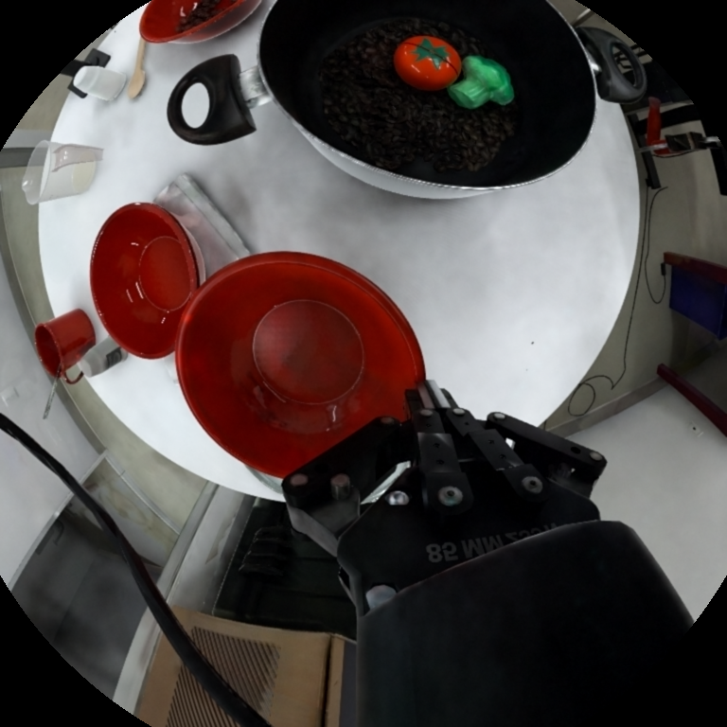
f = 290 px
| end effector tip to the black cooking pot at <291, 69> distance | 29 cm |
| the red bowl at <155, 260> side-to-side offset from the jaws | Left: 27 cm |
